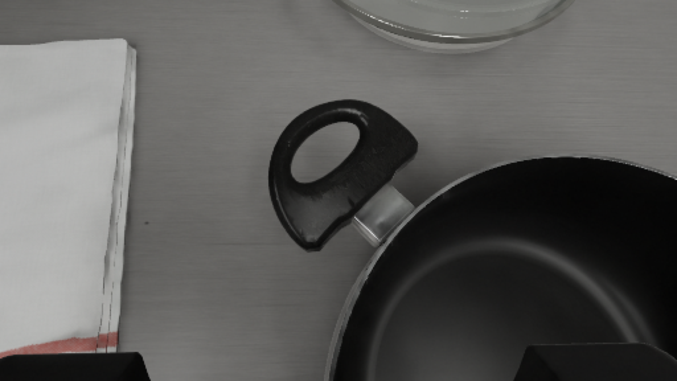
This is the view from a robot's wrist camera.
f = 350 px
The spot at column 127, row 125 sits 285 mm from the camera.
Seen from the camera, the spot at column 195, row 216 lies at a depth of 264 mm.
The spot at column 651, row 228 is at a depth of 211 mm.
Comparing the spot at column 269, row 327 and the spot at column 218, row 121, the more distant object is the spot at column 218, row 121.
